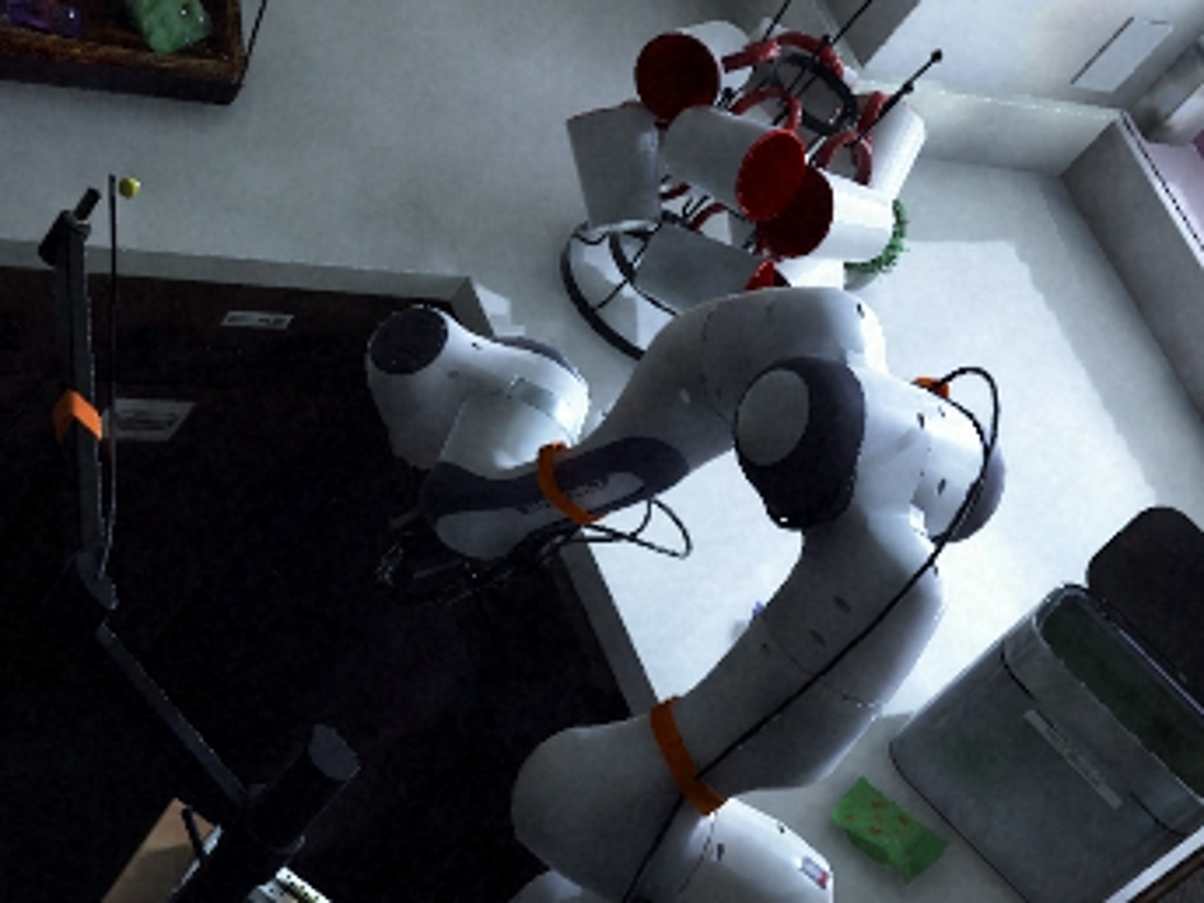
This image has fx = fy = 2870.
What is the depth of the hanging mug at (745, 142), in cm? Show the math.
Actual size ≈ 12.5 cm
Opposite edges: (686, 109), (801, 174)
Apparent size = √((801 − 686)² + (174 − 109)²) = 132 px
Depth = focal length × actual size ÷ apparent size = 2870 × 12.5 ÷ 132 = 271.8 cm
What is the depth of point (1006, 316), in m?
3.297
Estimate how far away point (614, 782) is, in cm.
203.2
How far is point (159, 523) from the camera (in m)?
3.027
